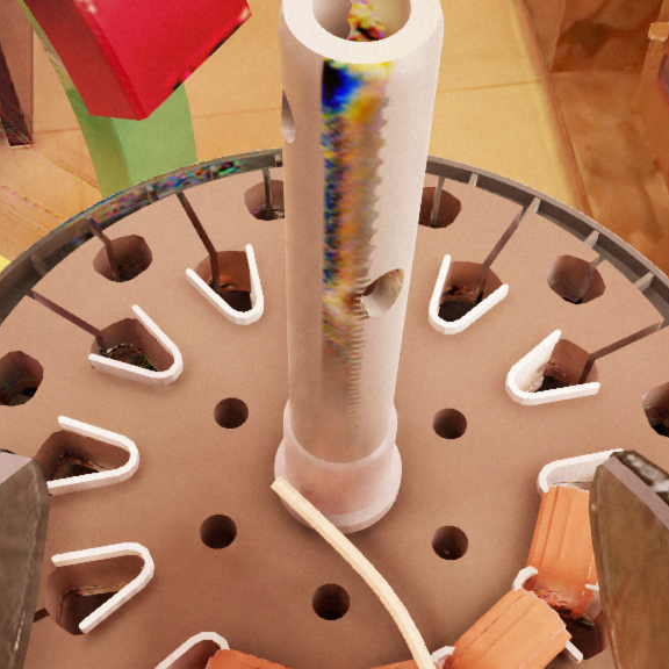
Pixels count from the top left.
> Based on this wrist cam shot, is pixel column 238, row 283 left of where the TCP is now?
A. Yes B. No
A. Yes
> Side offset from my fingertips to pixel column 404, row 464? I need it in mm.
right 14 mm
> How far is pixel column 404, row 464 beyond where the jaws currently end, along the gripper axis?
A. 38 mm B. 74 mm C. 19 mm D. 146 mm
C. 19 mm
